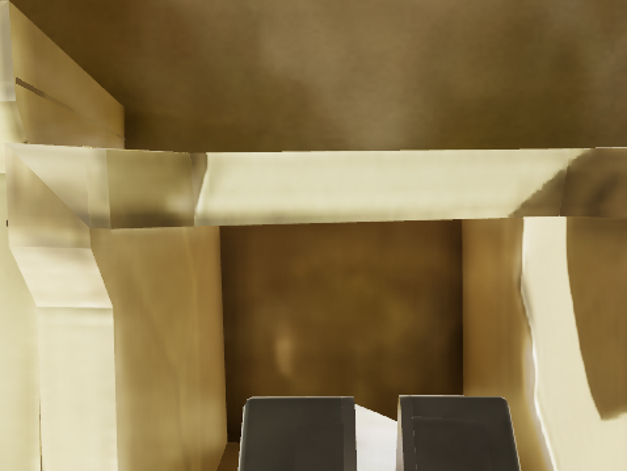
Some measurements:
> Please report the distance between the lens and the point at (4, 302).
approximately 147 millimeters
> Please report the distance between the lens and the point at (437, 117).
approximately 261 millimeters
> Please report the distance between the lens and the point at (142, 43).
approximately 259 millimeters
